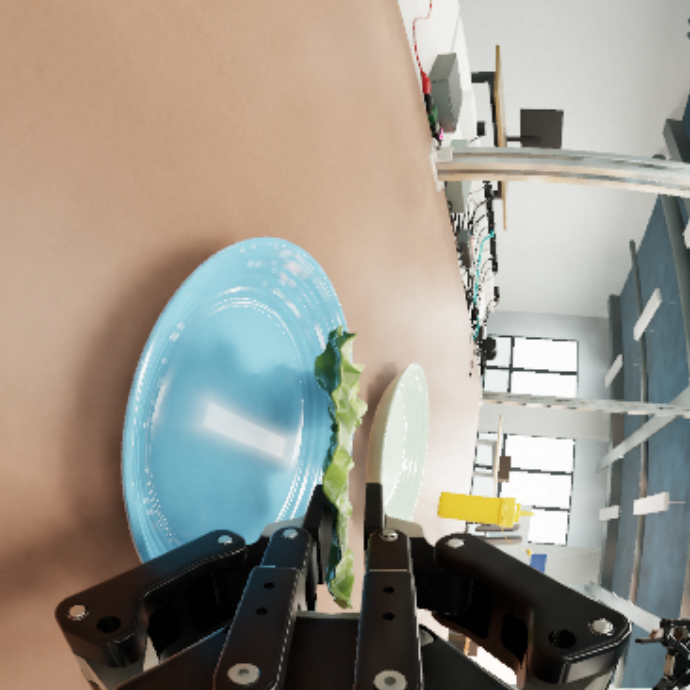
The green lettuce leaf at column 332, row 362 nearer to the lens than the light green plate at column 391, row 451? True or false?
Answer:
True
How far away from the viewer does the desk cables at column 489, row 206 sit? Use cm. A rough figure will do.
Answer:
Around 117 centimeters
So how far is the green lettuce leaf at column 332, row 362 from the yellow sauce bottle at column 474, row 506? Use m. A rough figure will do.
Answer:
Around 0.73 meters
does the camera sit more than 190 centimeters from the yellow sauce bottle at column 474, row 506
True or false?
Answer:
False
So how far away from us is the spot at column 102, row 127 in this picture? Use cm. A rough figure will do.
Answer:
Around 13 centimeters
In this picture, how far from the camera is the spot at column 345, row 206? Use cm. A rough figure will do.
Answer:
Around 33 centimeters
